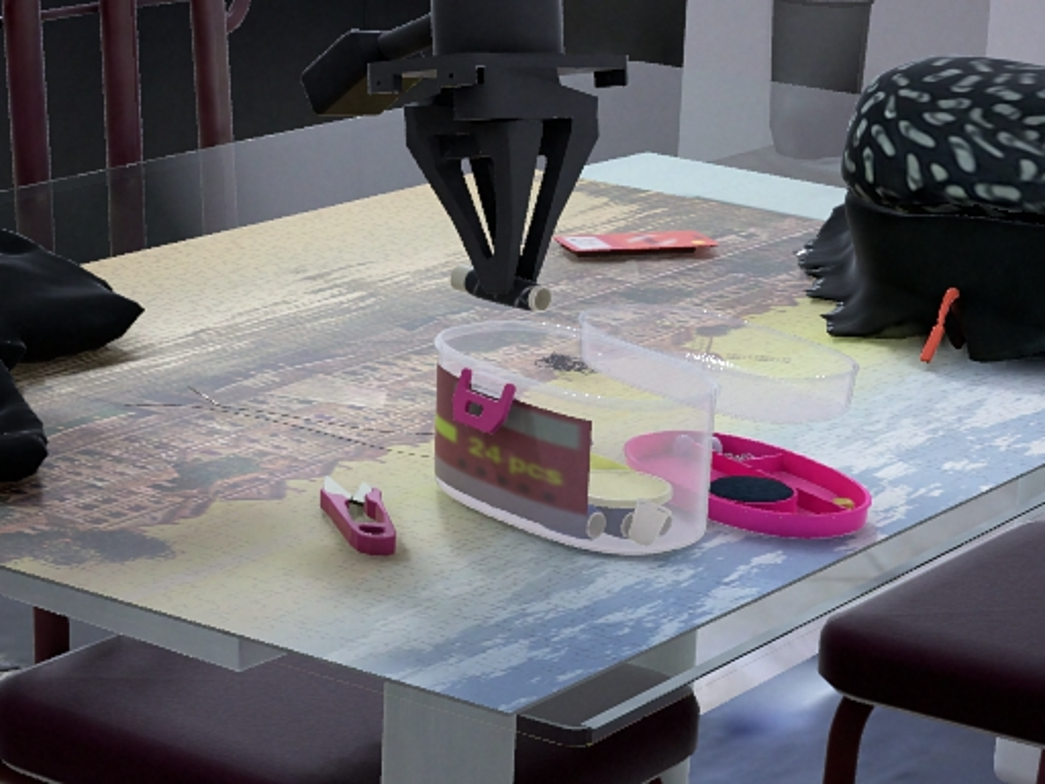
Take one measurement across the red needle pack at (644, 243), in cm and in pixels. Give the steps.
Physical size ≈ 9.6 cm
Endpoints: (563, 247), (716, 241)
Size in pixels = √((716 − 563)² + (247 − 241)²) = 153 px
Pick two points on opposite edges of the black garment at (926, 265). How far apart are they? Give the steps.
Physical size ≈ 6.7 cm
Endpoints: (913, 336), (936, 214)
Size in pixels = √((936 − 913)² + (336 − 214)²) = 124 px
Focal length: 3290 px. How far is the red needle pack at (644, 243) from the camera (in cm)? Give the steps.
Distance = focal length × physical size ÷ size in pixels = 3290 × 9.6 ÷ 153 = 206.4 cm
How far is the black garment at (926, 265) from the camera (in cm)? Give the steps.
Distance = focal length × physical size ÷ size in pixels = 3290 × 6.7 ÷ 124 = 177.8 cm
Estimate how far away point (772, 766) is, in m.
3.241
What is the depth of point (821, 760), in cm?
326.3
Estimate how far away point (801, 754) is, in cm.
327.7
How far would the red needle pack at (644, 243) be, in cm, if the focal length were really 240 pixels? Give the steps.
Distance = focal length × physical size ÷ size in pixels = 240 × 9.6 ÷ 153 = 15.1 cm
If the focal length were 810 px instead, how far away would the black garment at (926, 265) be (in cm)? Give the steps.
Distance = focal length × physical size ÷ size in pixels = 810 × 6.7 ÷ 124 = 43.8 cm
